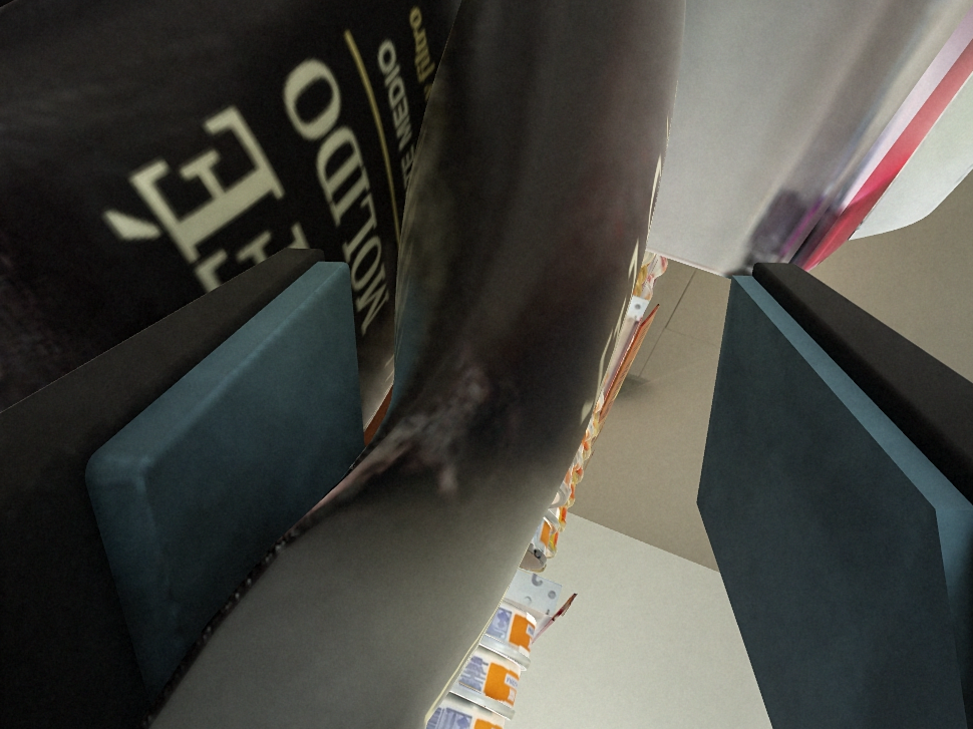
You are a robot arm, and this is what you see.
The distance separating pixel (264, 121) from the fingertips is forty millimetres.
Pixel (961, 55) lies ahead of the gripper tips, along the gripper axis, by fifty-one millimetres.
The forward distance from the fingertips along the gripper's axis to pixel (674, 32) is sixteen millimetres.
To grasp pixel (961, 55), the jaws have to slide right.
Pixel (674, 32) lies to the gripper's right.
